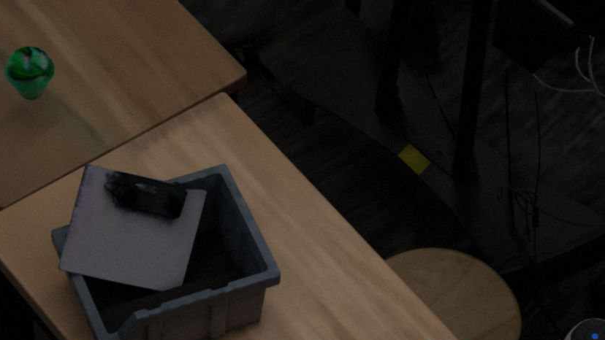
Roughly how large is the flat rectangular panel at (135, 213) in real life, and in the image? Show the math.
True span ≈ 20.1 cm
Opposite edges: (120, 283), (144, 176)
Span in the image = √((144 - 120)² + (283 - 176)²) = 110 px
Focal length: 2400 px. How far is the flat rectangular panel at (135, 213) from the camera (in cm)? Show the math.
Distance from the camera = focal length × true span / span in the image = 2400 × 20.1 / 110 = 438.5 cm
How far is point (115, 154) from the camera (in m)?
4.702
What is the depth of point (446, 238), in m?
5.877
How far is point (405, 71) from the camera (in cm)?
588.4
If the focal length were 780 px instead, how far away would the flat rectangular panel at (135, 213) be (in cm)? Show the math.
Distance from the camera = focal length × true span / span in the image = 780 × 20.1 / 110 = 142.5 cm
